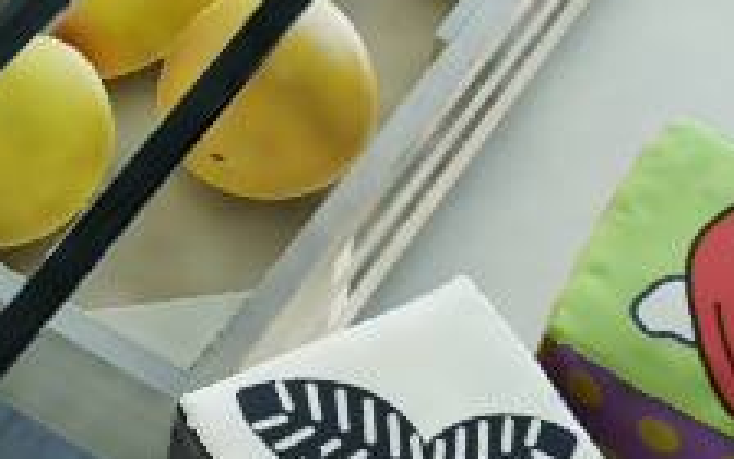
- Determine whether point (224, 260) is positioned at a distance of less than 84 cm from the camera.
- Yes
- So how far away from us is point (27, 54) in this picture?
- Approximately 45.6 cm
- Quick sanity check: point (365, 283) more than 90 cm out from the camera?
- No
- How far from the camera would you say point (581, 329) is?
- Approximately 38.9 cm
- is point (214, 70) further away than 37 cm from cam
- No
